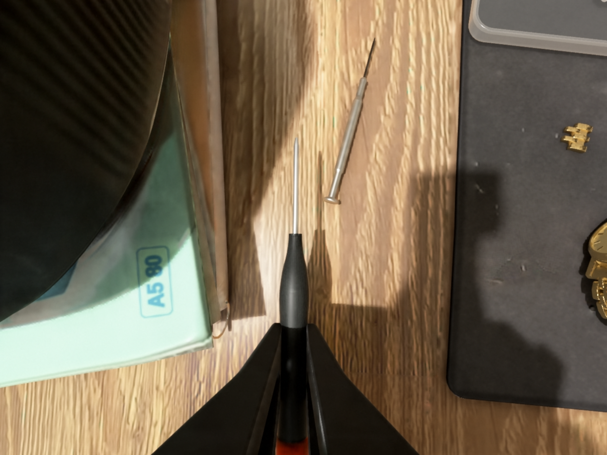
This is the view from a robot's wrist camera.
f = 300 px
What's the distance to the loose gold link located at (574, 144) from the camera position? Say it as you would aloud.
five inches

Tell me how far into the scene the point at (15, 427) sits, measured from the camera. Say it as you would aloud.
five inches

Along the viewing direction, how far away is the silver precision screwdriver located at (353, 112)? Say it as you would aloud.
five inches

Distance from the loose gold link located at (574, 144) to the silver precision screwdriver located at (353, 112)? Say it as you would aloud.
three inches

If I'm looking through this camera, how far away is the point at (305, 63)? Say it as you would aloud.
five inches

